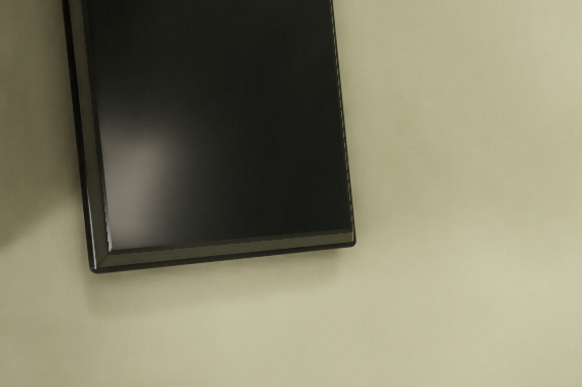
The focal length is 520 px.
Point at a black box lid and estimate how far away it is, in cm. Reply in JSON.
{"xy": [178, 169], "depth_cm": 19.9}
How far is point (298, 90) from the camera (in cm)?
21.8
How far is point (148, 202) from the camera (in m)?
0.19
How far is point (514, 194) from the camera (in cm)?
30.0
